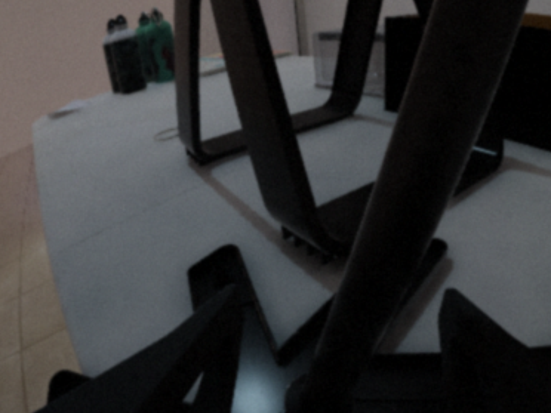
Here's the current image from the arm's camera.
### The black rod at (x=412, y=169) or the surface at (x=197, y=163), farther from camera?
the surface at (x=197, y=163)

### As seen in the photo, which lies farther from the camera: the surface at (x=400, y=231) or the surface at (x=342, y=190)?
the surface at (x=342, y=190)

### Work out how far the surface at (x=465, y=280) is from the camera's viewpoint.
7.5 inches

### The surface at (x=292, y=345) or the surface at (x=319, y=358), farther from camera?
the surface at (x=292, y=345)

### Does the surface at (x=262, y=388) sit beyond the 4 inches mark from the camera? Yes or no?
yes

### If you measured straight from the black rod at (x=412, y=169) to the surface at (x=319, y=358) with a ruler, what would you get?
2.5 inches

